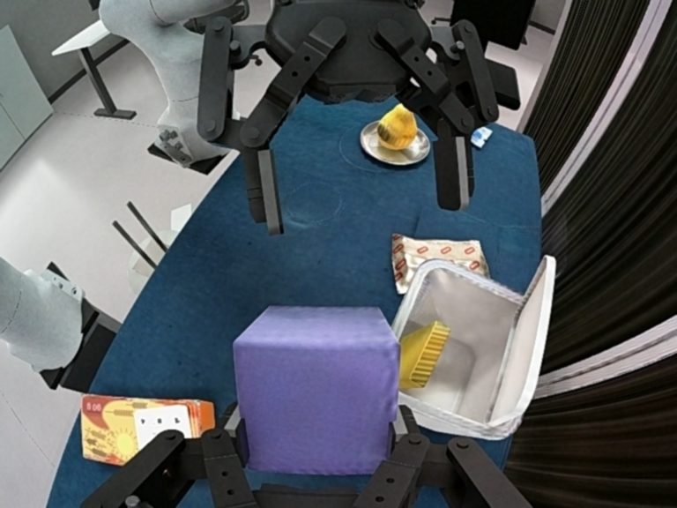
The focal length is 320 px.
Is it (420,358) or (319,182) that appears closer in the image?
(420,358)

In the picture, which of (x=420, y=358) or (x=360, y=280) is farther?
(x=360, y=280)

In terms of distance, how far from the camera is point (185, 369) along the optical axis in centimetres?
38.9

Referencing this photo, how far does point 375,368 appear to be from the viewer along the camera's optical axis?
12.1cm

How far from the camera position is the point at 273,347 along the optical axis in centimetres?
12.1

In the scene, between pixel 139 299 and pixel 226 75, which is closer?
pixel 226 75

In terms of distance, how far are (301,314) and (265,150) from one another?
90 millimetres

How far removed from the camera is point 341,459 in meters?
0.124

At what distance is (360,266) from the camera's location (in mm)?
471

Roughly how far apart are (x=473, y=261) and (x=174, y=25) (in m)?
0.639

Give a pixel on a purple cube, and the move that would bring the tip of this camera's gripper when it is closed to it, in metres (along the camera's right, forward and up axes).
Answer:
(322, 379), offset (0.003, -0.028, 0.031)

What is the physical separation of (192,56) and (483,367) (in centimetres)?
62.8

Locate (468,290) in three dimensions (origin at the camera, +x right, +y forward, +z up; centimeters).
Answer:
(13.2, 30.2, -3.7)

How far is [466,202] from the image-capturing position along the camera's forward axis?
149mm

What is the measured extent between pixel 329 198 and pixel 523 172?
420 mm

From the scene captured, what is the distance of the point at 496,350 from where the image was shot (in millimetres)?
333

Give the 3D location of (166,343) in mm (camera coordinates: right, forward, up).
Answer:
(-254, 407, -132)

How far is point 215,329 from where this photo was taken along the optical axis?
0.420 m

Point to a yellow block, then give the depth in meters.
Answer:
(413,354), 0.319 meters

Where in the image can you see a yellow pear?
(399, 123)
